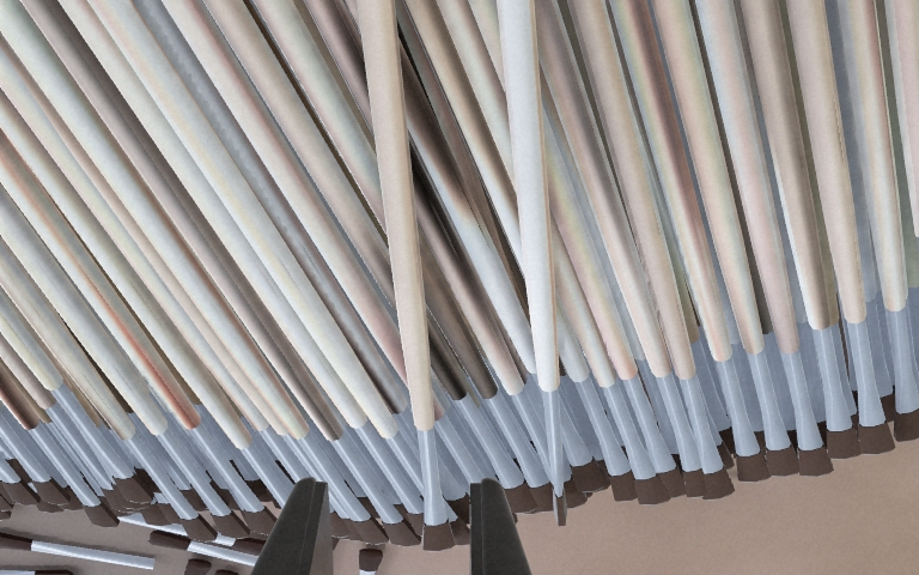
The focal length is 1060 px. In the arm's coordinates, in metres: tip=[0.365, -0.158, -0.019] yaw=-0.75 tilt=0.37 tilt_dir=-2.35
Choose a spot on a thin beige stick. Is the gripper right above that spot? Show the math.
Thin beige stick: at (530, 151)
Going straight down, the gripper lands at: (420, 154)
Offset right in the picture ≈ 0.015 m
Offset up in the picture ≈ 0.006 m
Picture right, in the arm's axes = (cos(yaw), sin(yaw)) = (cos(-0.75), sin(-0.75)) = (0.732, -0.682)
Picture up, in the arm's axes = (-sin(yaw), cos(yaw)) = (0.682, 0.732)
Move = offset right × picture right + offset up × picture up = 0.015 × (0.732, -0.682) + 0.006 × (0.682, 0.732) = (0.015, -0.006) m
Goal = tip + move = (0.365, -0.158) + (0.015, -0.006) = (0.380, -0.164) m
Distance to move = √(0.015² + (-0.006)²) = 0.016 m
Lined up (within 0.02 m)? 0.016 < 0.02, so yes
